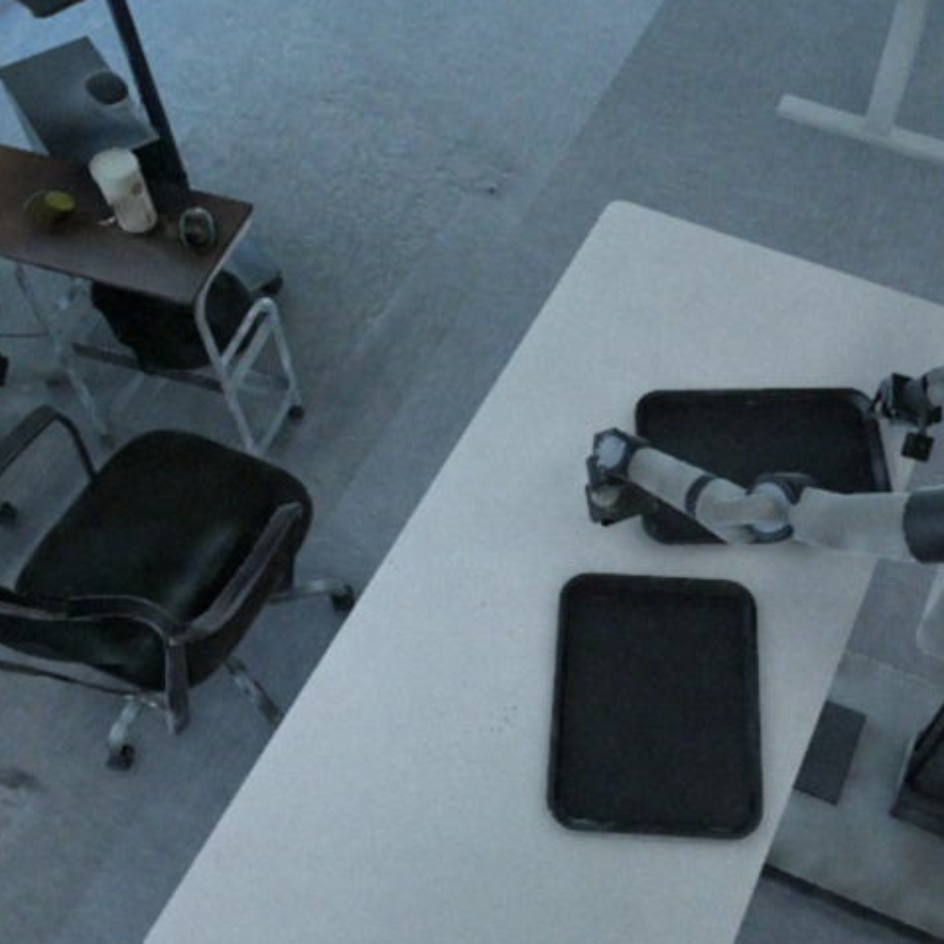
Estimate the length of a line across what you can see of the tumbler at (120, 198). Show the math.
True span ≈ 16.1 cm
Opposite edges: (105, 152), (133, 234)
Span in the image = √((133 − 105)² + (234 − 152)²) = 87 px
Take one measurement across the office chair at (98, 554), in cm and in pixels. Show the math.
True span ≈ 57.2 cm
Opposite edges: (6, 671), (196, 433)
Span in the image = √((196 − 6)² + (671 − 433)²) = 305 px
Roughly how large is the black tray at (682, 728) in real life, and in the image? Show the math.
True span ≈ 30.9 cm
Opposite edges: (551, 700), (760, 711)
Span in the image = √((760 − 551)² + (711 − 700)²) = 209 px
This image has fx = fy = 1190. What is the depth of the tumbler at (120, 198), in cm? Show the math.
Depth = focal length × true span / span in the image = 1190 × 16.1 / 87 = 220.2 cm
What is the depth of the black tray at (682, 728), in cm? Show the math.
Depth = focal length × true span / span in the image = 1190 × 30.9 / 209 = 175.9 cm
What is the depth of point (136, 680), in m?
2.130
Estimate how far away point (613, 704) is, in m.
1.784
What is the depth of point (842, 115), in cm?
353.3
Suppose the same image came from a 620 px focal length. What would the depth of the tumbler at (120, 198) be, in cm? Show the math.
Depth = focal length × true span / span in the image = 620 × 16.1 / 87 = 114.7 cm
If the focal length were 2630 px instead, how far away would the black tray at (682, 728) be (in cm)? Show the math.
Depth = focal length × true span / span in the image = 2630 × 30.9 / 209 = 388.8 cm
